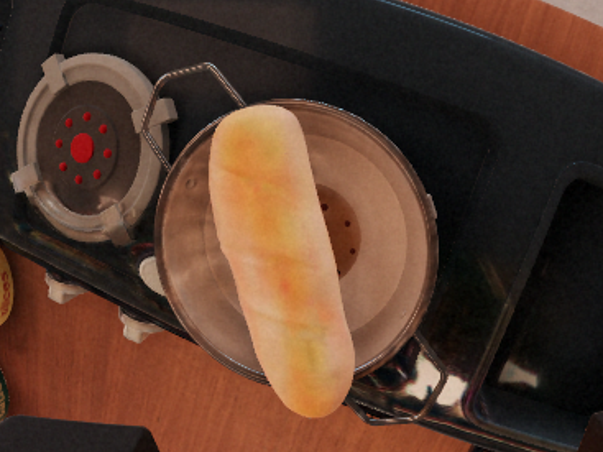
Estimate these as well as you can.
- What would you say the width of the yellow elongated food at (321,364) is?
Options: 1.2 inches | 0.4 inches | 0.6 inches | 0.8 inches
- 1.2 inches
- If you measured the yellow elongated food at (321,364) with a tape, what would you get along its longest side?
Options: 0.8 inches | 3.8 inches | 1.7 inches | 0.4 inches
- 3.8 inches
